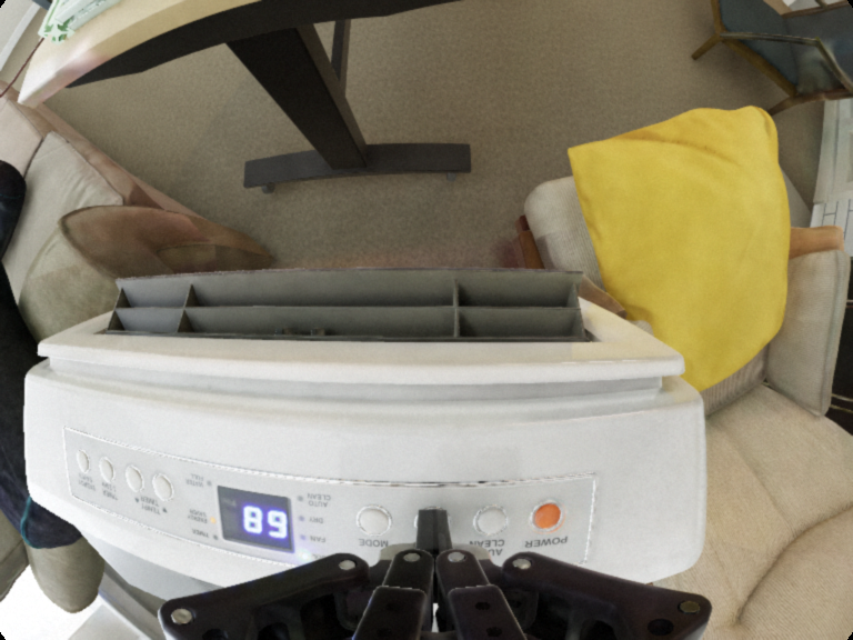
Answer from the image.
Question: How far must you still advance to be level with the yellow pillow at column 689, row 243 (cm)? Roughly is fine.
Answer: 22

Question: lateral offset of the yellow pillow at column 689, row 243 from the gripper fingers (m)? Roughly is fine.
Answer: 0.33 right

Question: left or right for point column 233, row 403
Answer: left

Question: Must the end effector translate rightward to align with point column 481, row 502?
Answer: yep

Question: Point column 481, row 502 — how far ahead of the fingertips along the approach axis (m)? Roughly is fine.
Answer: 0.01

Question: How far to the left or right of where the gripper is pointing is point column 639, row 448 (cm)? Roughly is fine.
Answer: 10 right

